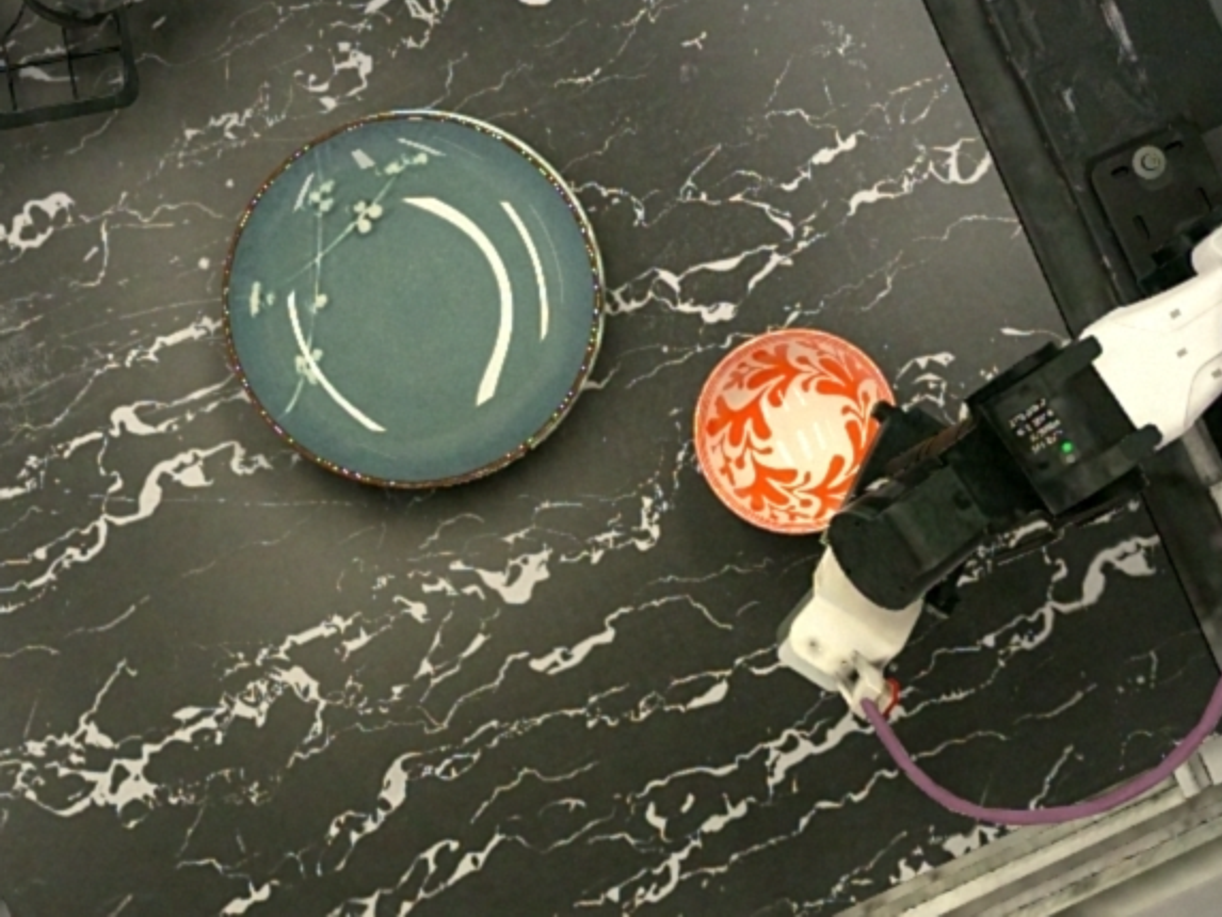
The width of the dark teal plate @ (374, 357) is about 0.2 m.
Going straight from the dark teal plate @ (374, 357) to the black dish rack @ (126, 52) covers 0.2 m.
